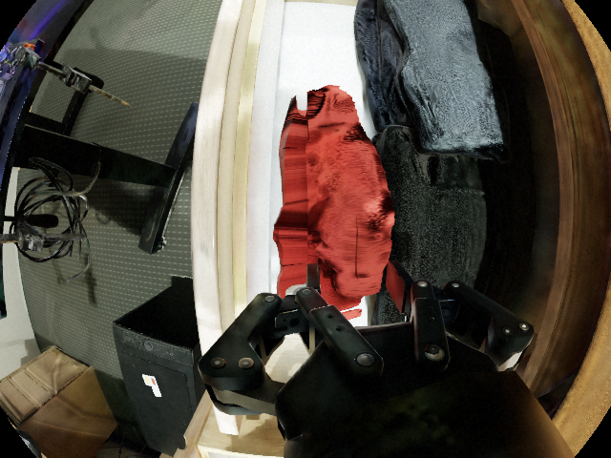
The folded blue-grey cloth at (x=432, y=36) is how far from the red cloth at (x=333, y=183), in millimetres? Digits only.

230

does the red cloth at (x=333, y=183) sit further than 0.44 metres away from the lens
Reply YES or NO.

NO

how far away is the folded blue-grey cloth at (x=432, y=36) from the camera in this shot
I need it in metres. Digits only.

0.201

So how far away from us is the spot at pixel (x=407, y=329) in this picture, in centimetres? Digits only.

8.8

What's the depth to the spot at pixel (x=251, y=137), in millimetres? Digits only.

187

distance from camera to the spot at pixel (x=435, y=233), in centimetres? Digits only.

24.5

